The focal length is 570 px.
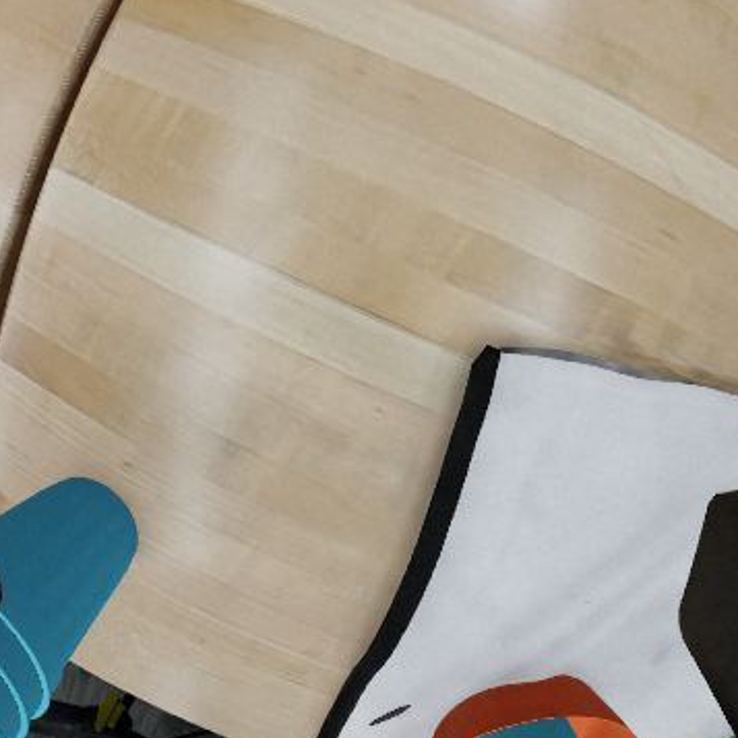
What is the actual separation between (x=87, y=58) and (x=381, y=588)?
0.974 feet

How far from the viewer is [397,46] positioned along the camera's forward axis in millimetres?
213

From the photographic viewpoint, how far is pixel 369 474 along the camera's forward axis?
259 millimetres

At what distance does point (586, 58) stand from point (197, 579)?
1.030 feet

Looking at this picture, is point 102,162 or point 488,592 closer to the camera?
point 102,162

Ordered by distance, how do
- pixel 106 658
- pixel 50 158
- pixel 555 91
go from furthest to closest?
pixel 106 658 → pixel 50 158 → pixel 555 91

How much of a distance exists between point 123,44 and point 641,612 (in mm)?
386

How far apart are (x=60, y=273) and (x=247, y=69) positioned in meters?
0.13

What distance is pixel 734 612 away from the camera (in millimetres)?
48

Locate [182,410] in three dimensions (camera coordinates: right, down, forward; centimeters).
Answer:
(-8.6, 2.1, 25.7)

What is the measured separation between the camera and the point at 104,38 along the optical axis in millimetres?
218

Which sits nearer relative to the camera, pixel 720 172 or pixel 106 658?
pixel 720 172

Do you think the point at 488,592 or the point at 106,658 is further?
the point at 106,658

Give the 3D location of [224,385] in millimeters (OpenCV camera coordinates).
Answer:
(-65, 9, 253)

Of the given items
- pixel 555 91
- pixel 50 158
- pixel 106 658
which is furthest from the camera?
pixel 106 658

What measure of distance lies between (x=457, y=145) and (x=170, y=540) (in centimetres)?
23.5

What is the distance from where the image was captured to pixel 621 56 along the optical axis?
0.21m

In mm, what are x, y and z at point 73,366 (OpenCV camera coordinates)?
(-144, 4, 256)

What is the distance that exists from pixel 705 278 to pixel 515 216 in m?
0.10

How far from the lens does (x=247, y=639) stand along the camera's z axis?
0.29 metres

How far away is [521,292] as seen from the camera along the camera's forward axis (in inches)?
9.26

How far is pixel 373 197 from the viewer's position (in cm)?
22.9

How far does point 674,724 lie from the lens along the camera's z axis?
29.5 centimetres
